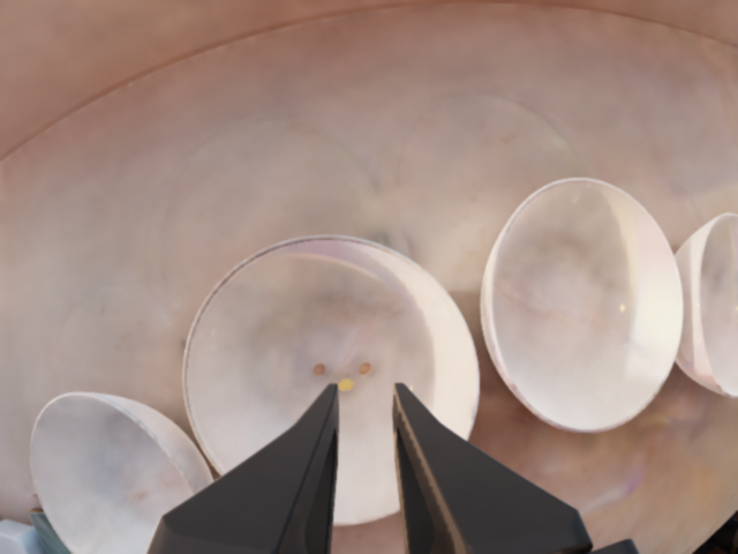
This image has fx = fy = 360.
Q: What's the depth of point <232, 429> in this frame in m? Answer in JSON.
A: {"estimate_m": 0.148}
Q: So how far away from us is the small white bowl seen at <600, 337> in this picture in m? Answer in JSON.
A: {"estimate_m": 0.182}
Q: Using depth, how far is the small white bowl seen at <600, 337> from point <615, 354> in m? Answer in JSON.
A: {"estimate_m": 0.015}
Q: Point <427, 353> closer than point <217, 539>? Answer in JSON.
A: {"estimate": false}
Q: How far apart are point <427, 353> and point <232, 429> in real space, point to point in m? Answer in JSON.
A: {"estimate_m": 0.099}
Q: What is the depth value of point <552, 401> in m? Answer in JSON.
A: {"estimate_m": 0.161}
